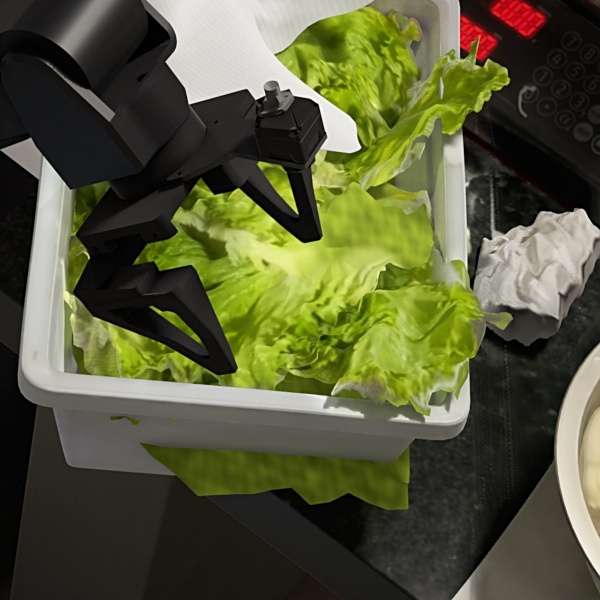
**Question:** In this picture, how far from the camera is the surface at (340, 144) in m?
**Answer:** I'd say 1.32m.

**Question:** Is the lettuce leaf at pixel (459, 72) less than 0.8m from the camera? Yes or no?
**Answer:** no

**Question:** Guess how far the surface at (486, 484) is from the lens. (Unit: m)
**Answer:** Close to 1.53m.

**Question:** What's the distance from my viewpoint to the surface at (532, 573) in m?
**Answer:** Approximately 1.49m.

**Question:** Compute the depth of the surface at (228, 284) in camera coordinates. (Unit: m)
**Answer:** About 1.43m.

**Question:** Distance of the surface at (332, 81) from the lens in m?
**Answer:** 1.55m.

